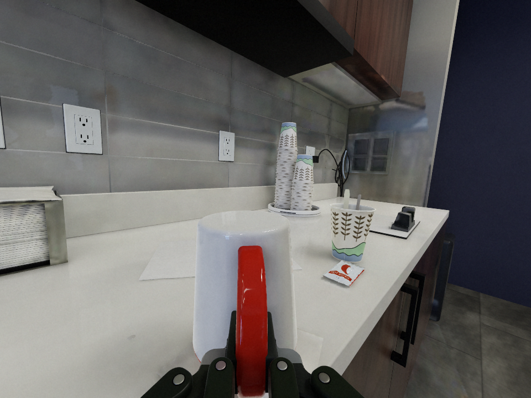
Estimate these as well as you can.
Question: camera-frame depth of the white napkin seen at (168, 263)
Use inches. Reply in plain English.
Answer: Maybe 16 inches.

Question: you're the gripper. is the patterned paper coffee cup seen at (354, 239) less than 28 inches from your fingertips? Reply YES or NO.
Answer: YES

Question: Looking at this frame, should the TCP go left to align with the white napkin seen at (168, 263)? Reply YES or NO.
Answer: YES

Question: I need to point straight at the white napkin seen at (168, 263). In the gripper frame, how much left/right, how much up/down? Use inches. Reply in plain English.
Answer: Go 6 inches left and 3 inches down.

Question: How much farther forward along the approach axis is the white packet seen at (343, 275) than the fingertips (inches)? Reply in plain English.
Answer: 8 inches ahead.

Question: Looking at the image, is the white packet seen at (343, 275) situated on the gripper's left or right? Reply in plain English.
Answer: From what I can see, right.

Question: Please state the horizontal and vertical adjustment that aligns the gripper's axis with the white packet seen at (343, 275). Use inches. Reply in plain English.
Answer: Shift 6 inches right and 3 inches down.

